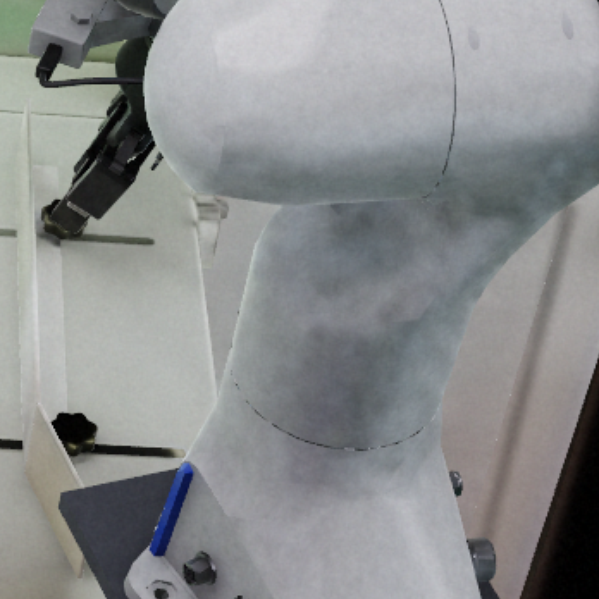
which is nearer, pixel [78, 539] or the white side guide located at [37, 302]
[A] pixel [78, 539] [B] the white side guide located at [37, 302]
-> [A]
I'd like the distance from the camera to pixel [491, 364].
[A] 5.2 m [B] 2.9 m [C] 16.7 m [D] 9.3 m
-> [B]
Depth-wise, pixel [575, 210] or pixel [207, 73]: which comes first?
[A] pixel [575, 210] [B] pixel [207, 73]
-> [B]
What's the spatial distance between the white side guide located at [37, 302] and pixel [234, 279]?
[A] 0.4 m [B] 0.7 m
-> [A]
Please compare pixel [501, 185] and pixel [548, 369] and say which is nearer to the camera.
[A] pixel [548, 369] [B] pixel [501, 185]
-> [B]
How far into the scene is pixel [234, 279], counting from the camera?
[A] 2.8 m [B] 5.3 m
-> [A]
